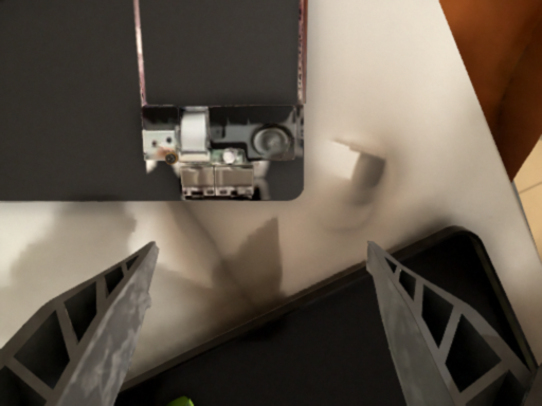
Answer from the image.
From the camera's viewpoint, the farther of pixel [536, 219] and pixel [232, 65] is pixel [536, 219].
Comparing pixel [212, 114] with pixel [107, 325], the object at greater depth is pixel [212, 114].
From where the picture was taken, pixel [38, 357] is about 96 millimeters away.
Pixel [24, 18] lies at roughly 186 millimeters from the camera.
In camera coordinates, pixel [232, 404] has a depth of 237 millimeters.
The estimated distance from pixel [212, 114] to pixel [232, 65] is 24 millimeters.
